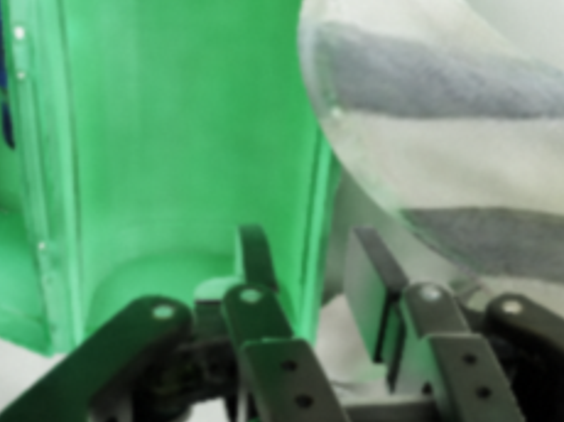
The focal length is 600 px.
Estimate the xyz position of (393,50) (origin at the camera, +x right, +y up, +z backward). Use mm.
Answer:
(22, 30, -109)

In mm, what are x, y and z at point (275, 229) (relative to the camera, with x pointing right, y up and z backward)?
(-2, -6, -193)

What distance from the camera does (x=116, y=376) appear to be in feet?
0.306

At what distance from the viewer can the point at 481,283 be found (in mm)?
138

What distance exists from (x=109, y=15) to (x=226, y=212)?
0.242ft

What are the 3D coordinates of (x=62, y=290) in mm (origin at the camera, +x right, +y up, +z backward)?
(-61, -22, -157)

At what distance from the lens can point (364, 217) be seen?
0.609 ft

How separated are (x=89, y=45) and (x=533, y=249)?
123 millimetres

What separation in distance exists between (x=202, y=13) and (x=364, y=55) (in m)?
0.067

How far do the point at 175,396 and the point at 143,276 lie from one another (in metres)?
0.083

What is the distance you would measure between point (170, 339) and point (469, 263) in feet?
0.240

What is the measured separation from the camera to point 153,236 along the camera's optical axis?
0.195 m

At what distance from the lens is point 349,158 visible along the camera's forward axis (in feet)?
0.425

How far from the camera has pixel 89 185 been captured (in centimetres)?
16.7

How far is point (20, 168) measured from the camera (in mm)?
139

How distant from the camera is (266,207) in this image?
191mm

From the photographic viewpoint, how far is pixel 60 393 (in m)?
0.087
